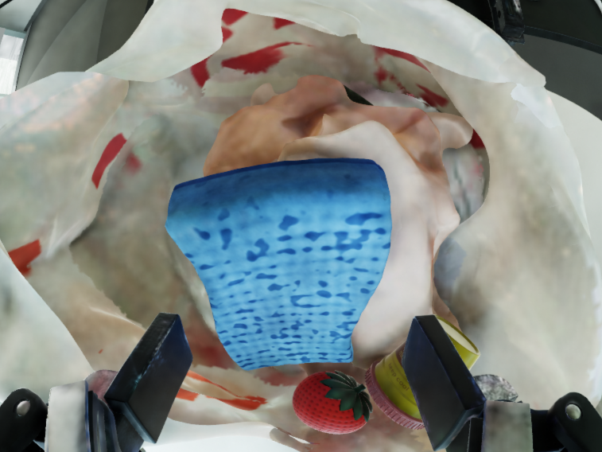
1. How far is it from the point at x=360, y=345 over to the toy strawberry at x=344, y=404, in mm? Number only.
34
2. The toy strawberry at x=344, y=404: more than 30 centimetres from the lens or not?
no
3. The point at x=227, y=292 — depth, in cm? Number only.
9.3
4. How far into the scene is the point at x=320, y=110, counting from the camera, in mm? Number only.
154
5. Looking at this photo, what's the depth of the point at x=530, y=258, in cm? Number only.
7.2
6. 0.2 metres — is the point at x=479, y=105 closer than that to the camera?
yes
